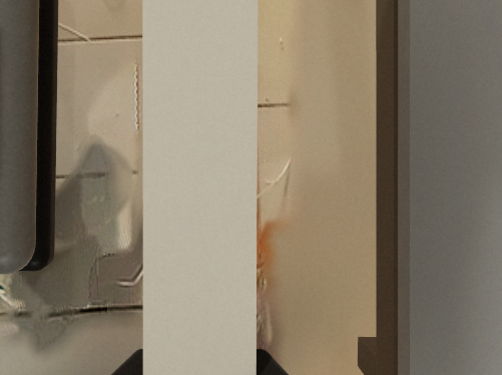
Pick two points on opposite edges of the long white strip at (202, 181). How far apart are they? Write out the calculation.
Physical span ≈ 1.6 cm
Edge pixels: (143, 181), (257, 181)
Span in the image = 257 − 143 = 114 px
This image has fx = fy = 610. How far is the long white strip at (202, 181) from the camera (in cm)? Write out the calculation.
Depth = focal length × physical span / span in the image = 610 × 1.6 / 114 = 8.6 cm
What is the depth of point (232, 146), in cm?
8.8
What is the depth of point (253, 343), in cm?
8.9
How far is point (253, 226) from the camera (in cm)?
8.8
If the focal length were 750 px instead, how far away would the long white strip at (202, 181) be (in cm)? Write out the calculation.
Depth = focal length × physical span / span in the image = 750 × 1.6 / 114 = 10.5 cm
